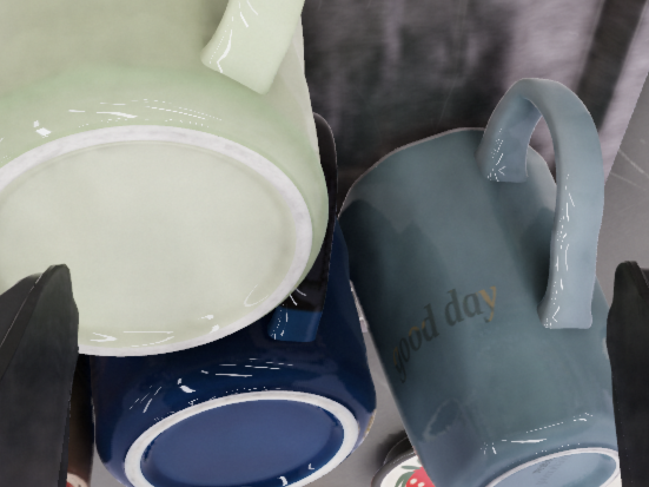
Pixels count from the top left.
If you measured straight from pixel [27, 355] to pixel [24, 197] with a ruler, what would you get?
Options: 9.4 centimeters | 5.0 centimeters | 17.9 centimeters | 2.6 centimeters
5.0 centimeters
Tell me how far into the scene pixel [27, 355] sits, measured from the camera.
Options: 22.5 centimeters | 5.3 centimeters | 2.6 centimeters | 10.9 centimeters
10.9 centimeters
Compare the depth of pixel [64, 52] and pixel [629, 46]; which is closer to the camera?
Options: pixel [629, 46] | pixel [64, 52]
pixel [64, 52]
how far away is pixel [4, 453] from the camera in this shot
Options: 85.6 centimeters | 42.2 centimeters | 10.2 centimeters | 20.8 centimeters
10.2 centimeters
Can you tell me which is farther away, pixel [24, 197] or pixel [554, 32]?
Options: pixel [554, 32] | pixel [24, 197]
pixel [554, 32]
